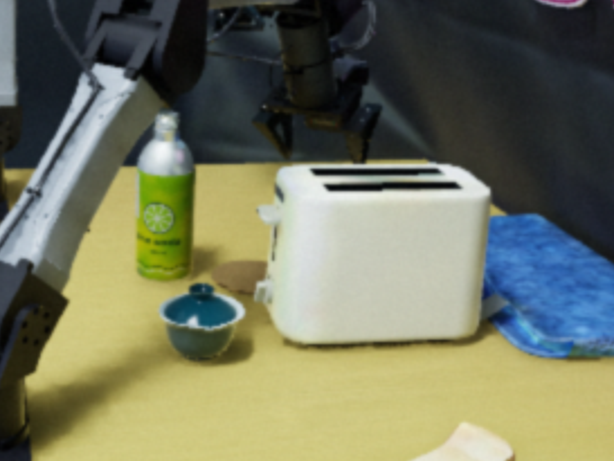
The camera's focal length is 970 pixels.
Q: The white toaster @ [374, 237] — depth?
A: 982 millimetres
Q: Which lies at a shorter distance from the camera: the teacup @ [181, 342] or the blue folded towel @ [556, 277]?
A: the teacup
Q: Is the separation between the teal teaware @ [212, 306] and the camera under 2000 millimetres? Write 1 for yes and 0 for no.
A: 1
Q: Does the camera see point [500, 336] at a greater distance than point [48, 223]? Write 1 for yes and 0 for no.
A: 1
Q: Let me know whether point [565, 268] is farther from the camera than 630 millimetres. Write 1 for yes and 0 for no.
A: 1
Q: Work out how far the white toaster @ [374, 237] is from the teal teaware @ [212, 306].
A: 177 millimetres
